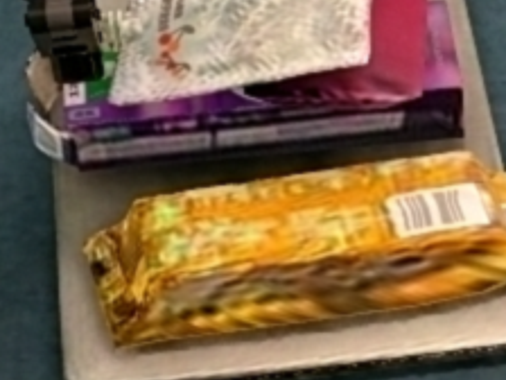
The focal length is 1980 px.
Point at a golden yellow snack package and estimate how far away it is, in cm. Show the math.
Location: (321, 225)
Edge pixels: (312, 171), (333, 318)
Size in the image = sqrt((333 - 312)**2 + (318 - 171)**2) = 148 px
Physical size ~ 6.6 cm
Distance from the camera = focal length * physical size / size in the image = 1980 * 6.6 / 148 = 88.3 cm
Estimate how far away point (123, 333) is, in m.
0.867
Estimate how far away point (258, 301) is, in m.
0.859
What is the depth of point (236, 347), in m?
0.876
